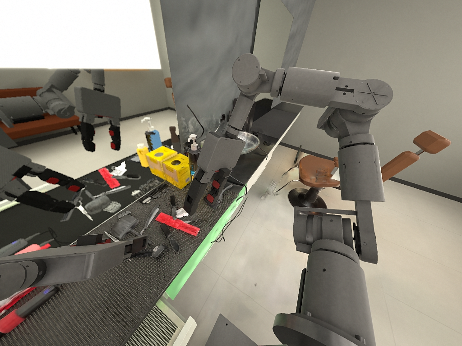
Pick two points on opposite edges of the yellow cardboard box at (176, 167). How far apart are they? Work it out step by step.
Physical size ≈ 18.5 cm
Endpoints: (173, 156), (182, 188)
Size in the image = sqrt((182 - 173)^2 + (188 - 156)^2) = 33 px
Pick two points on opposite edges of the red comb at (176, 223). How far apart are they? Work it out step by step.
Physical size ≈ 20.5 cm
Endpoints: (157, 215), (198, 232)
Size in the image = sqrt((198 - 157)^2 + (232 - 215)^2) = 44 px
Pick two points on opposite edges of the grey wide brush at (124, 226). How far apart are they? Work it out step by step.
Physical size ≈ 8.0 cm
Endpoints: (122, 216), (126, 235)
Size in the image = sqrt((126 - 122)^2 + (235 - 216)^2) = 19 px
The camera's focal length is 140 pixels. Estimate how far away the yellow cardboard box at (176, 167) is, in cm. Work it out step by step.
Distance = focal length * physical size / size in the image = 140 * 18.5 / 33 = 78.5 cm
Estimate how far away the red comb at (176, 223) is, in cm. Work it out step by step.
Distance = focal length * physical size / size in the image = 140 * 20.5 / 44 = 65.2 cm
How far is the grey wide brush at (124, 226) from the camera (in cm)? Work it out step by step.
Distance = focal length * physical size / size in the image = 140 * 8.0 / 19 = 58.9 cm
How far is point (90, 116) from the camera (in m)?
0.444
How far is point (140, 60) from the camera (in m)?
0.500
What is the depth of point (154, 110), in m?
0.614
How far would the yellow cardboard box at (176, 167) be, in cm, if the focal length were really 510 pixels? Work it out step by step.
Distance = focal length * physical size / size in the image = 510 * 18.5 / 33 = 285.9 cm
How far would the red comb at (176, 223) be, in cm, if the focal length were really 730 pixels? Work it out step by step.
Distance = focal length * physical size / size in the image = 730 * 20.5 / 44 = 340.1 cm
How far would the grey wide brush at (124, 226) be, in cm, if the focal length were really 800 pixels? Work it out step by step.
Distance = focal length * physical size / size in the image = 800 * 8.0 / 19 = 336.8 cm
